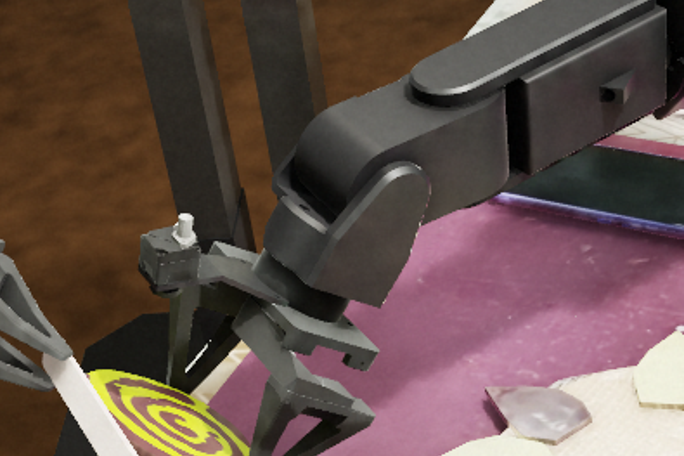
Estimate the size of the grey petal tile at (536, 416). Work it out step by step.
Physical size: about 5.3 cm
Endpoints: (500, 416), (590, 416)
Apparent size = 590 - 500 = 90 px
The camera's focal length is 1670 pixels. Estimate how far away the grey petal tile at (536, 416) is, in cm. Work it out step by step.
Depth = focal length * physical size / apparent size = 1670 * 5.3 / 90 = 98.3 cm
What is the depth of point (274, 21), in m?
1.38
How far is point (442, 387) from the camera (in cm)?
108.4
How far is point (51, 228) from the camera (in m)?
2.69
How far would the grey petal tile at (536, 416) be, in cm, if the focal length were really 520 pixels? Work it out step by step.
Depth = focal length * physical size / apparent size = 520 * 5.3 / 90 = 30.6 cm
